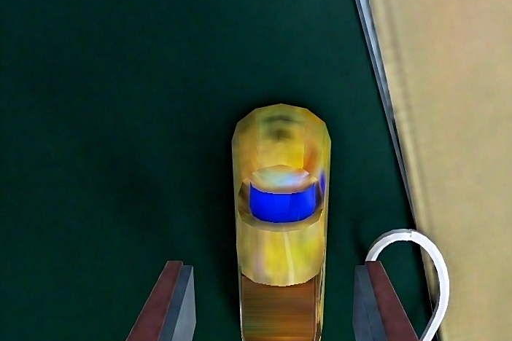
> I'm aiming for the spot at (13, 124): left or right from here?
left
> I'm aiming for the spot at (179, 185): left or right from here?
left
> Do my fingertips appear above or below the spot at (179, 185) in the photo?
below
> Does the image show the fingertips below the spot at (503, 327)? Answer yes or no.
no
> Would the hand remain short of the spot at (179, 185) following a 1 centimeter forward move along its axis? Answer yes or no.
yes
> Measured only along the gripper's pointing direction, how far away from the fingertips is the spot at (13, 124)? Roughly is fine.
0.02 meters
